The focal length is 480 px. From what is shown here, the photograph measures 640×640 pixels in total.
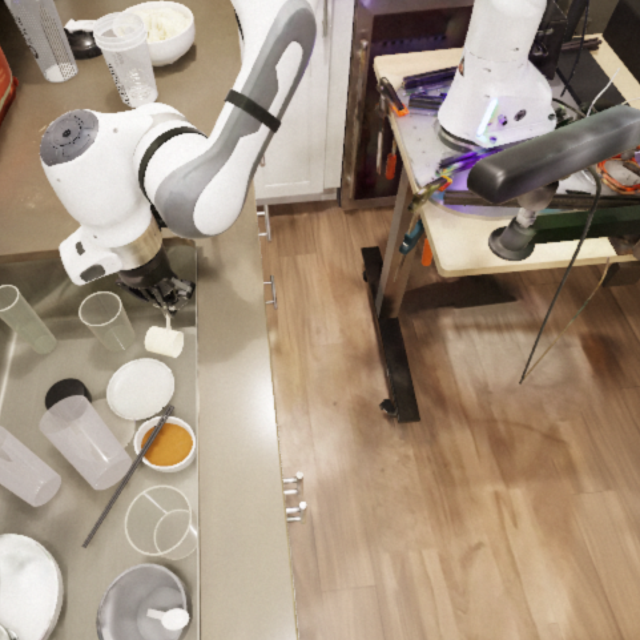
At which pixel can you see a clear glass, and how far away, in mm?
[160,527], 669 mm

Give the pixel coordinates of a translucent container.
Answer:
[31,484]

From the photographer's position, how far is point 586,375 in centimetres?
169.1

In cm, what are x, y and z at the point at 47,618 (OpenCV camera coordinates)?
(-37.1, 40.5, 59.8)

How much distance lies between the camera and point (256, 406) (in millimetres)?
588

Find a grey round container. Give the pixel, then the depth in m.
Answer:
(152, 590), 0.626 m

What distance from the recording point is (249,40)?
0.47 m

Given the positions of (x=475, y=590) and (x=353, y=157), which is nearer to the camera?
(x=475, y=590)

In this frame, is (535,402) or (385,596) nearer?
(385,596)

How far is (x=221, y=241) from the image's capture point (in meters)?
0.74

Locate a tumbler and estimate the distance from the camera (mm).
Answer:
(15, 314), 729 mm

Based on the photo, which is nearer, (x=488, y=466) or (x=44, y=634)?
(x=44, y=634)

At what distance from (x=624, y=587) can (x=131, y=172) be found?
158.2 centimetres

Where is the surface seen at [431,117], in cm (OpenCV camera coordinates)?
(23.6, -43.4, 108.7)

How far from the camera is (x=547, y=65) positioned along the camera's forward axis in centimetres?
109.9

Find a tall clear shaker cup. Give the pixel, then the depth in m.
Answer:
(41,36), 0.896 m

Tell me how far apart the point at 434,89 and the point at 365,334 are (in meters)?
0.85

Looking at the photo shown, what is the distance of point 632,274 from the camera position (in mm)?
926

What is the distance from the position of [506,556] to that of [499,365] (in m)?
0.62

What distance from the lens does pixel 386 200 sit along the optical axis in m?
2.07

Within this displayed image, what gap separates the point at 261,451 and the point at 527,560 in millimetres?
1151

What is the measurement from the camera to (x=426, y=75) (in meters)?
1.14
